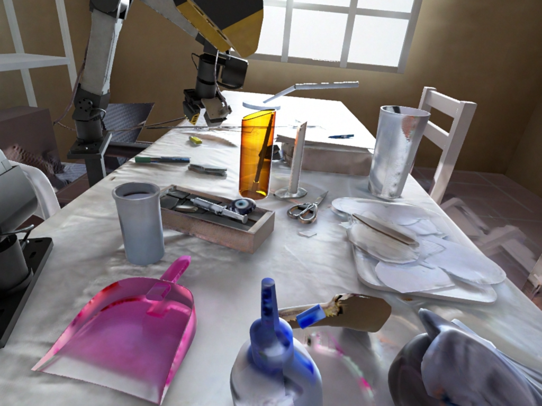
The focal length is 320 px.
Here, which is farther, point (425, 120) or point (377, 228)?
point (425, 120)

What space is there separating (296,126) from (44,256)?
1036mm

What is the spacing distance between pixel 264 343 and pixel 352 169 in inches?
28.77

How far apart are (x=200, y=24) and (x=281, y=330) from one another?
0.313 meters

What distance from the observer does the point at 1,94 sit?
1.965 meters

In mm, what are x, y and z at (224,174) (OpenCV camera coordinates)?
(-116, -71, 792)

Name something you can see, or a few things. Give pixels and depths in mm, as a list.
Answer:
- cylindrical can [145, 212]: 438 mm
- pink dustpan [140, 313]: 387 mm
- amber glass cylinder [255, 182]: 669 mm

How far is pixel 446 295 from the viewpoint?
45.7 cm

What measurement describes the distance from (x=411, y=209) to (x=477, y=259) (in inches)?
7.03

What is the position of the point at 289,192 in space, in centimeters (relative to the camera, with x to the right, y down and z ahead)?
(4.2, -2.4, 72.9)

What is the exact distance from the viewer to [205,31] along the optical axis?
0.343 metres

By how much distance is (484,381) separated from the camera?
0.859 ft

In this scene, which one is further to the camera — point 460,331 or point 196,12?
point 196,12

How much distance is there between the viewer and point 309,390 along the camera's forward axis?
20.3cm

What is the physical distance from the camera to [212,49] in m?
0.795

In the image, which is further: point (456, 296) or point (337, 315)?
point (456, 296)

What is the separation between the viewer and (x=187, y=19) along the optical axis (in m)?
0.346

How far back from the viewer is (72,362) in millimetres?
324
